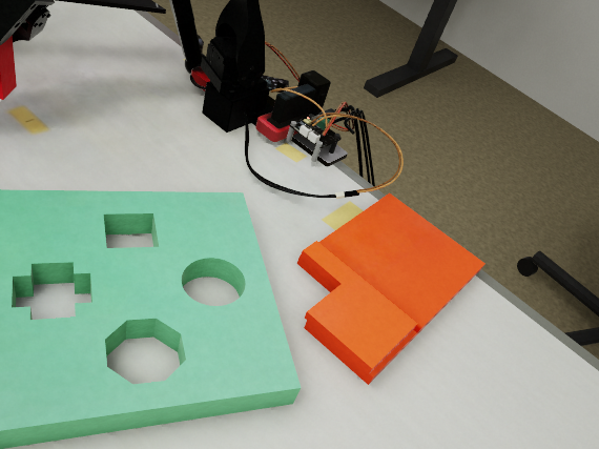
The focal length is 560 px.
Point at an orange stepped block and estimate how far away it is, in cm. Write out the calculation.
Position in the image: (369, 300)
Opposite edges: (331, 233), (425, 325)
Size in the image = √((425 − 331)² + (325 − 233)²) = 132 px
Actual size ≈ 10.6 cm
Depth = focal length × actual size / size in the image = 560 × 10.6 / 132 = 45.0 cm
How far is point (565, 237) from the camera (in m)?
1.897
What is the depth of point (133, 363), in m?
0.344
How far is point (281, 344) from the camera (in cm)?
35.8
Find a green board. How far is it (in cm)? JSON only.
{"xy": [128, 303], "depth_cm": 34.5}
